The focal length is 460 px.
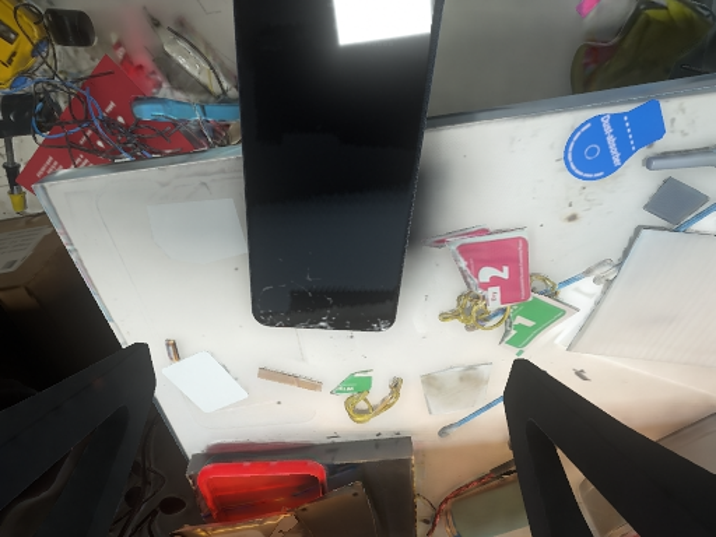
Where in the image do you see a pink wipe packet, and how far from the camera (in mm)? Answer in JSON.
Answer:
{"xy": [498, 276], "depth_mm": 229}

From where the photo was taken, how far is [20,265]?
2.934ft

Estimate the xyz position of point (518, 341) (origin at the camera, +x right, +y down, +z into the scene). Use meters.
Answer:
(0.091, 0.042, 0.261)

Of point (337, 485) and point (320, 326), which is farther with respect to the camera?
point (337, 485)

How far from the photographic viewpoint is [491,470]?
329 millimetres

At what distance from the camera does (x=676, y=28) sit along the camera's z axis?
2.724 feet

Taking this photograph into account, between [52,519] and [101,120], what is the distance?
0.902 metres

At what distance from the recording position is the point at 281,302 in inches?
9.24

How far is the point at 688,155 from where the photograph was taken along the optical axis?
198 mm

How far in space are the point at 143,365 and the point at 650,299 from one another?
24.8 centimetres

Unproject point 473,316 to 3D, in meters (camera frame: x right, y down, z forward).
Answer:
(0.061, 0.026, 0.243)

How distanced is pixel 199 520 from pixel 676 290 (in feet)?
2.734

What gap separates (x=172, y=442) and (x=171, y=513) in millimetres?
184

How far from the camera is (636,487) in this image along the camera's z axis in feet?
0.224

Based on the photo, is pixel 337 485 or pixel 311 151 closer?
pixel 311 151

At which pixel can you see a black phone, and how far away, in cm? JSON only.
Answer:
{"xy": [306, 66], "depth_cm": 17.5}

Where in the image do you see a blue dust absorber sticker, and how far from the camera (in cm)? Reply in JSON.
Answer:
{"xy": [597, 153], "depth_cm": 20.2}

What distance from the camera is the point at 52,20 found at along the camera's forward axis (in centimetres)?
81.3

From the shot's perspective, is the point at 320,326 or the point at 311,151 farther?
the point at 320,326

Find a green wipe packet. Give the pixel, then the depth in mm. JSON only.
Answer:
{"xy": [548, 312], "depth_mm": 247}

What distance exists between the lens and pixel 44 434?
74 millimetres

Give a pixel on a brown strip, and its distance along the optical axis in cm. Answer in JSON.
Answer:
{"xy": [313, 383], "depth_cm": 27.7}
